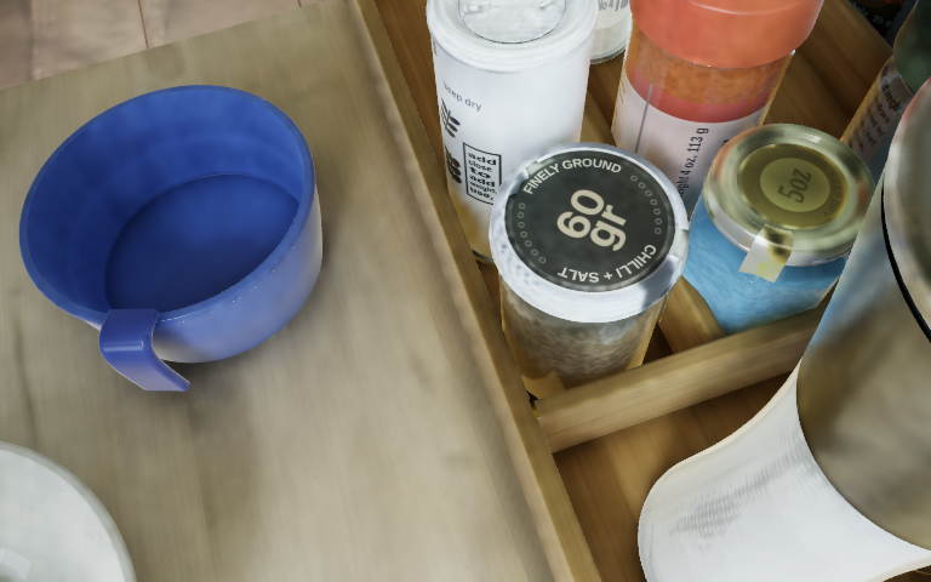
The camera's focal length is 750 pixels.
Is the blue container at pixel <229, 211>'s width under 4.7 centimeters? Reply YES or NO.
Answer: NO
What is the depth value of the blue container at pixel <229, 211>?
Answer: about 32.5 centimeters
